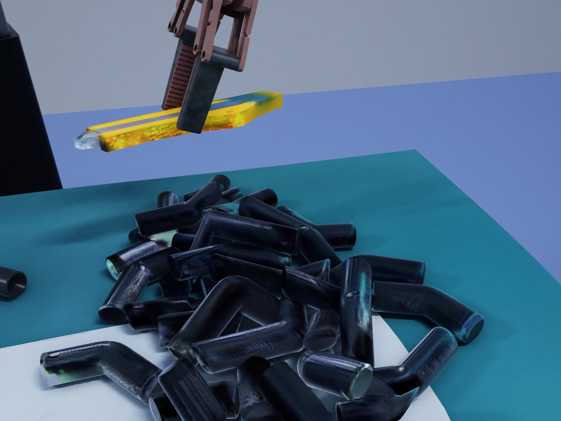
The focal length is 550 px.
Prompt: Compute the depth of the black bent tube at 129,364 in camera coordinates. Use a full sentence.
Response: Relative to the camera, the black bent tube at 129,364 sits at a depth of 35.3 centimetres.

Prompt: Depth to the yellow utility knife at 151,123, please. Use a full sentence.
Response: The camera is separated from the yellow utility knife at 151,123 by 44.3 centimetres.

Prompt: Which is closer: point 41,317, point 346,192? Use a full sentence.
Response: Between point 41,317 and point 346,192, the one more in the foreground is point 41,317.

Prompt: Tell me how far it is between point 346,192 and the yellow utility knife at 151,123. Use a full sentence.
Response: Point 346,192 and the yellow utility knife at 151,123 are 22.9 centimetres apart.

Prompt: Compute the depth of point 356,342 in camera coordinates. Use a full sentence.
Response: In this image, the depth of point 356,342 is roughly 35.4 centimetres.

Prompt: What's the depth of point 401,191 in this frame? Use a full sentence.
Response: The range from the camera to point 401,191 is 57.8 centimetres.

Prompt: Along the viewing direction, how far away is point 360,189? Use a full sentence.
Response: The depth at point 360,189 is 58.7 centimetres.

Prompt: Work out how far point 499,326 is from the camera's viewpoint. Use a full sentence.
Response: The camera sees point 499,326 at a depth of 40.0 centimetres.

